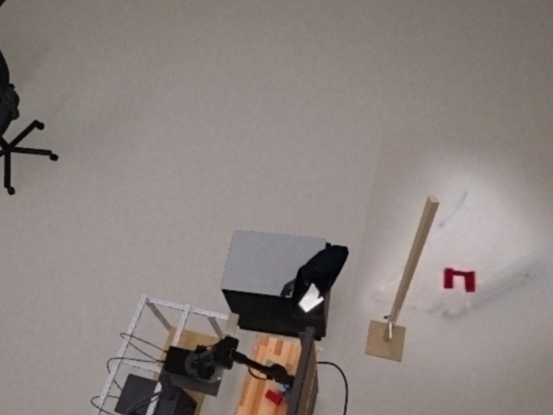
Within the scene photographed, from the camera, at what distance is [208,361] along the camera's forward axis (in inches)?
72.21

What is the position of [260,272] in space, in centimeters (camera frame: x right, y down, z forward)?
(-7.3, 29.2, 217.3)

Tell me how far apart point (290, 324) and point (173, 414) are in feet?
2.354

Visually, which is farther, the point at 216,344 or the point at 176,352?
the point at 176,352

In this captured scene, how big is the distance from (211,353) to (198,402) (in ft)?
2.459

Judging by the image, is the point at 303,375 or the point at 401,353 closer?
the point at 303,375

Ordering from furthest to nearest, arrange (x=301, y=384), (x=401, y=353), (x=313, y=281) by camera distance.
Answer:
(x=401, y=353)
(x=313, y=281)
(x=301, y=384)

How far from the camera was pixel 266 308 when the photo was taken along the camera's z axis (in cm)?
225.0

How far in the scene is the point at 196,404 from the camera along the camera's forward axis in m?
2.215

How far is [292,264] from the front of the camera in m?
2.182

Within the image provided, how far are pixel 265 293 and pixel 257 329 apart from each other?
1.673 ft

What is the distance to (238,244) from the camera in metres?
2.261

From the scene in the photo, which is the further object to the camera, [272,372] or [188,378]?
[188,378]

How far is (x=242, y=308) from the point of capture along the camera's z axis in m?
2.302

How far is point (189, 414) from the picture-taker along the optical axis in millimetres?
2130

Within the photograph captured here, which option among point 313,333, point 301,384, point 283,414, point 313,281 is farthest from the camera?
point 313,281

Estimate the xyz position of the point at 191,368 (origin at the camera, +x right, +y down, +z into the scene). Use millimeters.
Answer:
(-315, 600, 1778)

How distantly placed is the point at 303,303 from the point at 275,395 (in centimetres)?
40.4

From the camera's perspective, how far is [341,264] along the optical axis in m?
2.144

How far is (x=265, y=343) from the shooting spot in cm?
198.8

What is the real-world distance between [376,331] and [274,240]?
75.5cm

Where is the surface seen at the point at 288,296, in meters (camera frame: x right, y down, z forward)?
(0.053, 0.388, 2.097)

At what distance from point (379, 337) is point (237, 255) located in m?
0.872
